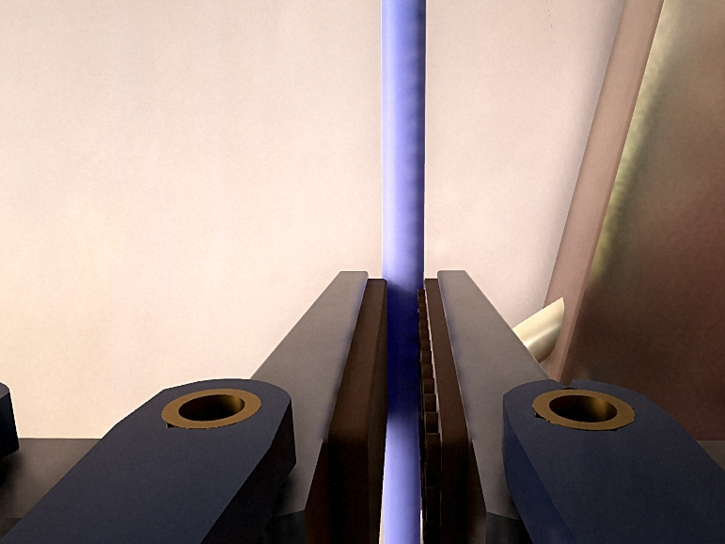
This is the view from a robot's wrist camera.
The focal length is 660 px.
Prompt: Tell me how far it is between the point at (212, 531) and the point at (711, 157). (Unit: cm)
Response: Roughly 11.4 centimeters

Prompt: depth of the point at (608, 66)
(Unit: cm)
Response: Roughly 14.6 centimeters

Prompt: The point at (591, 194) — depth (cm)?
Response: Roughly 13.1 centimeters

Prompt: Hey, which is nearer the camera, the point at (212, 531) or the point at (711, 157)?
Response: The point at (212, 531)

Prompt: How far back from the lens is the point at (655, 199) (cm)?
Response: Roughly 11.7 centimeters

